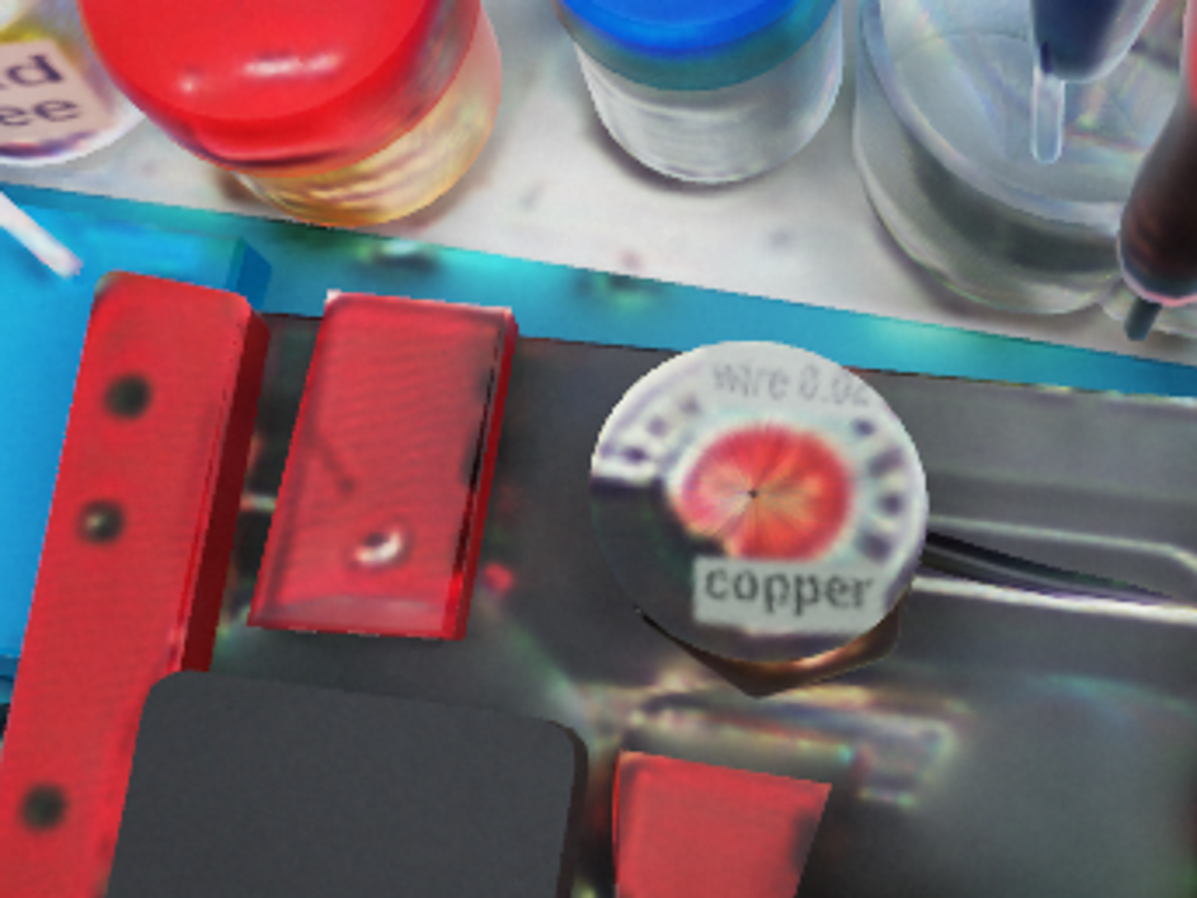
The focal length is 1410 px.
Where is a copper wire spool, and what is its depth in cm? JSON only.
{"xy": [718, 475], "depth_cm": 11.8}
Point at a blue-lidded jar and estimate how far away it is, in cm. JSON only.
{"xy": [715, 134], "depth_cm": 14.9}
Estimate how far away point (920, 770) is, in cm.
13.7
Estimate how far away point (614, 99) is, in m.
0.15
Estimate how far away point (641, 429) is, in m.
0.12
